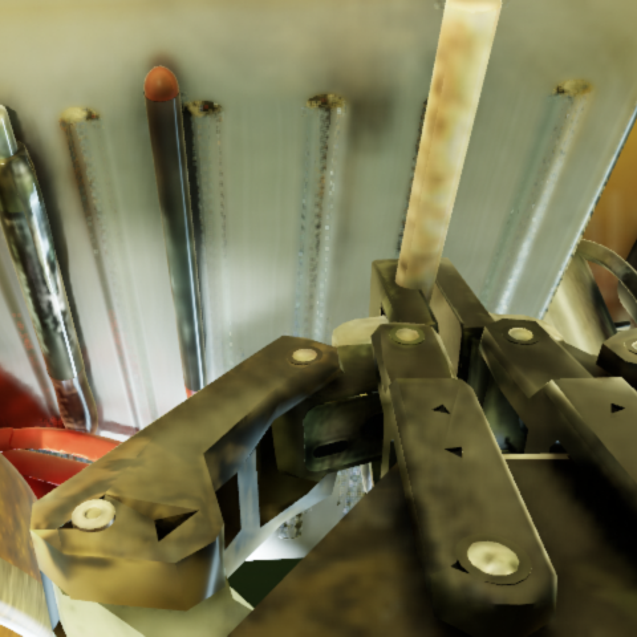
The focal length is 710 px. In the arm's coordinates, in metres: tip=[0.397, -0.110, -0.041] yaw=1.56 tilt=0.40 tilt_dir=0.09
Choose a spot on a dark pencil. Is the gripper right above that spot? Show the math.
Dark pencil: pixel (183, 304)
Where the gripper would land: (379, 206)
Error right in the picture ~ -0.055 m
Error up in the picture ~ -0.026 m
Picture right, in the arm's axes = (cos(yaw), sin(yaw)) = (cos(1.56), sin(1.56)) = (0.011, 1.000)
Picture up, in the arm's axes = (-sin(yaw), cos(yaw)) = (-1.000, 0.011)
Move = error right * picture right + error up * picture up = -0.055 * (0.011, 1.000) + (-0.026) * (-1.000, 0.011) = (0.025, -0.055) m
Target = tip + move = (0.397, -0.110) + (0.025, -0.055) = (0.422, -0.165) m
Length of the move = sqrt(0.025**2 + (-0.055)**2) = 0.060 m
Lined up (within 0.02 m)? 0.060 >= 0.02, so no
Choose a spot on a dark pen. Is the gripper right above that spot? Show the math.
Dark pen: pixel (5, 173)
Where the gripper would land: (379, 206)
Error right in the picture ~ -0.091 m
Error up in the picture ~ 0.026 m
Picture right, in the arm's axes = (cos(yaw), sin(yaw)) = (cos(1.56), sin(1.56)) = (0.011, 1.000)
Picture up, in the arm's axes = (-sin(yaw), cos(yaw)) = (-1.000, 0.011)
Move = error right * picture right + error up * picture up = -0.091 * (0.011, 1.000) + 0.026 * (-1.000, 0.011) = (-0.027, -0.091) m
Target = tip + move = (0.397, -0.110) + (-0.027, -0.091) = (0.370, -0.201) m
Length of the move = sqrt((-0.027)**2 + (-0.091)**2) = 0.095 m
Lined up (within 0.02 m)? 0.095 >= 0.02, so no
